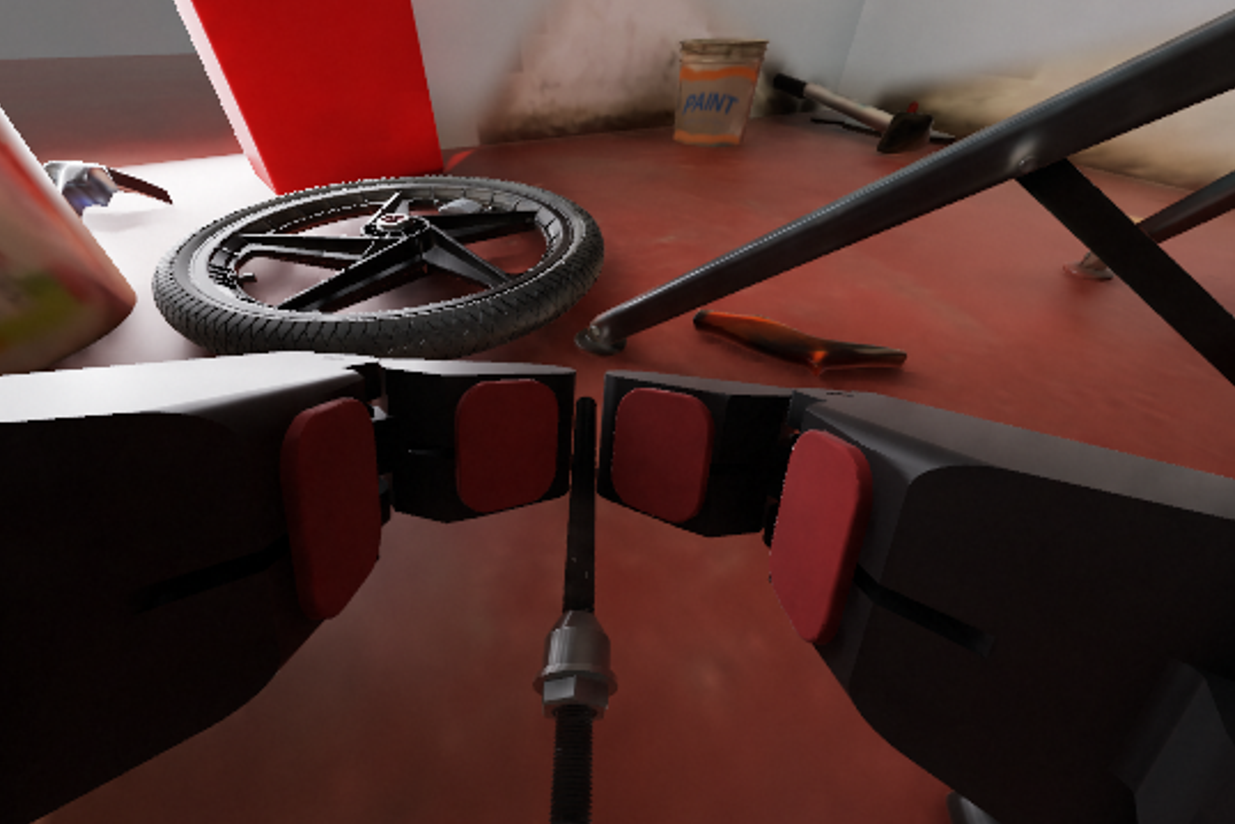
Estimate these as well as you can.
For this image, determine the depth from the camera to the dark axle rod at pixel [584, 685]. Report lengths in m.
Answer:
0.097 metres.
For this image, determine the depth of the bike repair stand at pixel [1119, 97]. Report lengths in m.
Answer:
0.210 metres.
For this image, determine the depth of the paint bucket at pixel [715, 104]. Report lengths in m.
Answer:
1.037 metres.
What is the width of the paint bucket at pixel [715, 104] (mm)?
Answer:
182 millimetres.
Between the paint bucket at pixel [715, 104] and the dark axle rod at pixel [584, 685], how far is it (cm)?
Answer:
132.4 centimetres.
